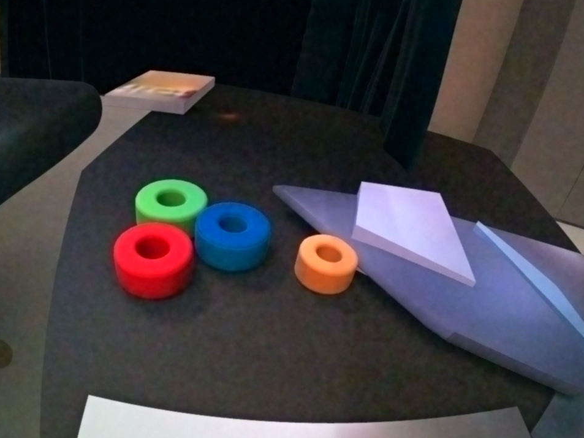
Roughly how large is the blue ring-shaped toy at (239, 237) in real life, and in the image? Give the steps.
Physical size ≈ 3.5 cm
Opposite edges: (195, 237), (270, 237)
Apparent size = 270 - 195 = 75 px
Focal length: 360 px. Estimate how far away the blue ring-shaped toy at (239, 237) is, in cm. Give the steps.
Depth = focal length · physical size / apparent size = 360 · 3.5 / 75 = 16.8 cm
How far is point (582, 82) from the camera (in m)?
1.254
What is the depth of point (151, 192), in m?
0.172
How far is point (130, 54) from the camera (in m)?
1.009
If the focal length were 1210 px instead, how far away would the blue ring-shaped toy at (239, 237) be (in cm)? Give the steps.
Depth = focal length · physical size / apparent size = 1210 · 3.5 / 75 = 56.5 cm
